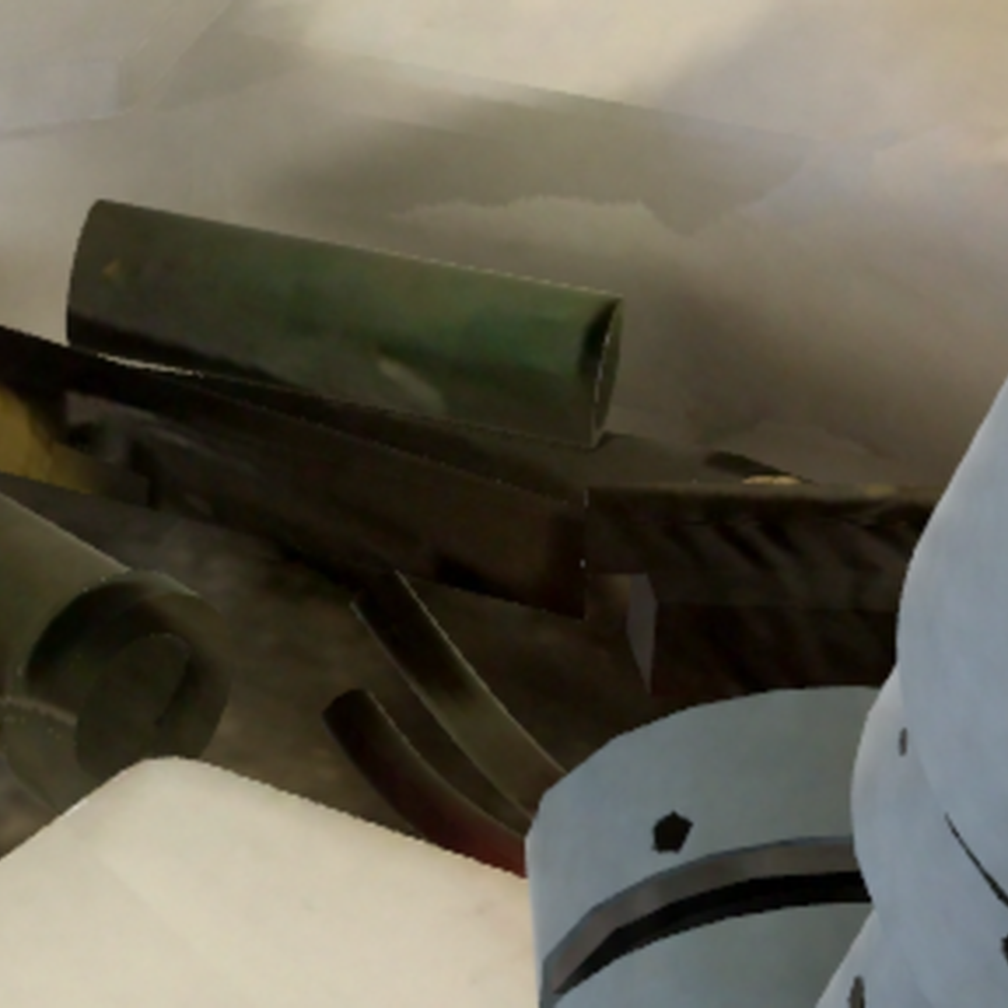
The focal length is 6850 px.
The dark green cylinder at pixel (519, 372) measures 4 centimetres across.
The range from the camera to the green pipe fitting is 147 centimetres.
In camera coordinates, the dark green cylinder at pixel (519, 372) has a depth of 156 centimetres.
The 3D distance between the red handled pliers at pixel (467, 705) and the green pipe fitting at pixel (15, 600) comes to 10 centimetres.
The span of the dark green cylinder at pixel (519, 372) along its longest direction is 13 centimetres.
